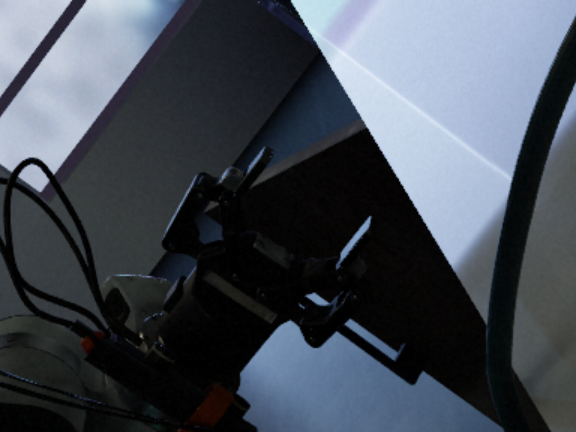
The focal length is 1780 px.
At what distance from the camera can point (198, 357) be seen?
129.2cm

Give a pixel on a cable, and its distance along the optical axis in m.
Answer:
(537, 131), 0.536 m

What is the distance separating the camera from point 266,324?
1304mm

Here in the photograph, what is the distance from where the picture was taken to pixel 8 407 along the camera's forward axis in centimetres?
124.3

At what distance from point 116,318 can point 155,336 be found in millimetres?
35

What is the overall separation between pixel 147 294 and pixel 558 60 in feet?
2.842

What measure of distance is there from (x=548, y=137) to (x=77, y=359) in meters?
0.846

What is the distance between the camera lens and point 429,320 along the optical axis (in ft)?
5.477

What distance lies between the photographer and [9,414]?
1.235 m

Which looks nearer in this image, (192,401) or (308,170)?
(192,401)

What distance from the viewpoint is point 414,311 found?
1671mm

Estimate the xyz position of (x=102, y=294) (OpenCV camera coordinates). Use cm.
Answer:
(-14.2, 6.0, 135.9)

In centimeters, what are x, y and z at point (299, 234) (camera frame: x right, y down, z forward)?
(1.1, 1.8, 166.4)

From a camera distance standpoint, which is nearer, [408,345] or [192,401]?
[192,401]

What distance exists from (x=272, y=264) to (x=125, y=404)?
155 millimetres

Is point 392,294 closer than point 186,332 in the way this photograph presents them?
No

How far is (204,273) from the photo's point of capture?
4.237 feet

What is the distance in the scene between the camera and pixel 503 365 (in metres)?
0.592
